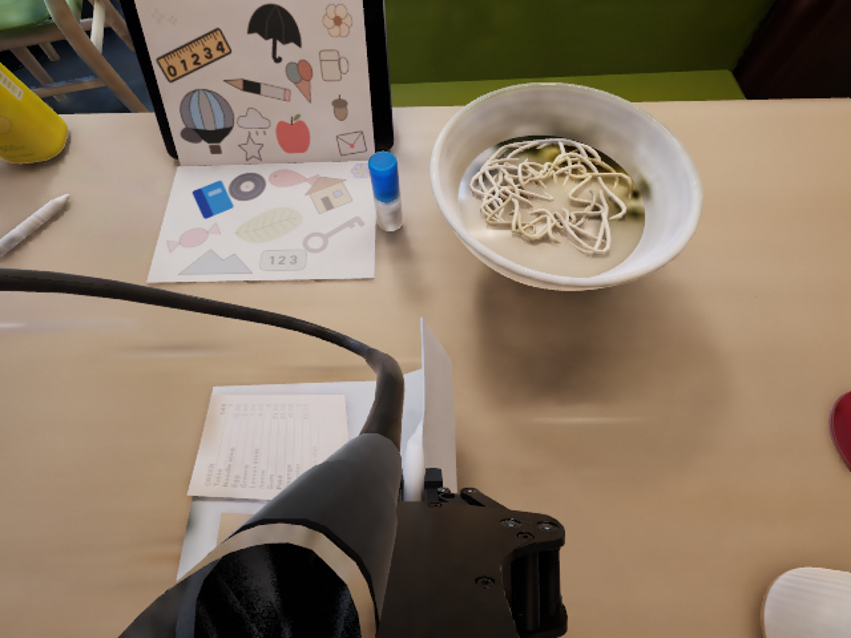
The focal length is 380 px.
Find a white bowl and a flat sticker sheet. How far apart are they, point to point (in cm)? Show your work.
White bowl: pixel (557, 208), depth ≈ 32.2 cm
Flat sticker sheet: pixel (302, 239), depth ≈ 38.6 cm
Gap across the image ≈ 23.7 cm
Depth gap = 38.6 - 32.2 = 6.4 cm
Distance = sqrt(gap across the image^2 + depth gap^2) = sqrt(23.7^2 + 6.4^2) = 24.5 cm
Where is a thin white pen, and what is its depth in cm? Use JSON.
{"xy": [5, 246], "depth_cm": 37.7}
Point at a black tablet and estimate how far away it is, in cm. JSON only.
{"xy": [384, 129], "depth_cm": 42.3}
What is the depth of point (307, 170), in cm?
42.4
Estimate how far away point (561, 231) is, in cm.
31.0
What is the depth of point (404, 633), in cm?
6.9
